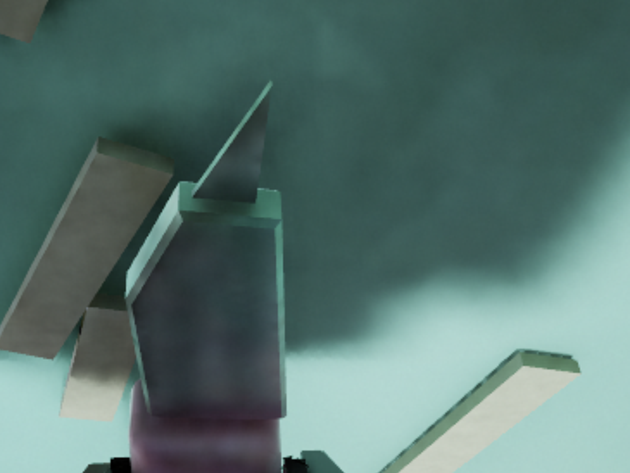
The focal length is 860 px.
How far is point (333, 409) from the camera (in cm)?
12.6
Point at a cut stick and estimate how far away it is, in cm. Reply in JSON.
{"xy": [454, 449], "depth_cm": 13.1}
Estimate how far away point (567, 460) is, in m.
0.142
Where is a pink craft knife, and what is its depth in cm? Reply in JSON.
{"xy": [180, 422], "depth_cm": 8.1}
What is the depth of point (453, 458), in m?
0.134
